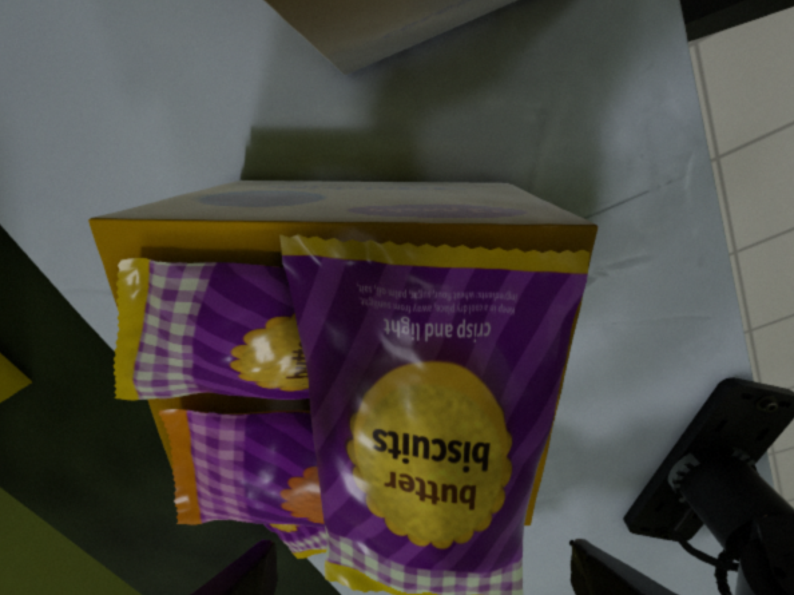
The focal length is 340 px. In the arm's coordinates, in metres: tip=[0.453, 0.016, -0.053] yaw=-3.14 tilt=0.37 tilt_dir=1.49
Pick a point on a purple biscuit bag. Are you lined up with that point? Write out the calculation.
Purple biscuit bag: at (219, 330)
Going straight down, the gripper lands at: (422, 500)
Offset right in the image ≈ -0.073 m
Offset up in the image ≈ 0.056 m
Image right, in the arm's axes = (cos(yaw), sin(yaw)) = (cos(-3.14), sin(-3.14)) = (-1.000, -0.002)
Image up, in the arm's axes = (-sin(yaw), cos(yaw)) = (0.002, -1.000)
Move = offset right · image right + offset up · image up = -0.073 · (-1.000, -0.002) + 0.056 · (0.002, -1.000) = (0.073, -0.056) m
Target = tip + move = (0.453, 0.016) + (0.073, -0.056) = (0.526, -0.040) m
Length of the move = √(0.073² + (-0.056)²) = 0.092 m
Lined up (within 0.02 m)? 0.092 ≥ 0.02, so no
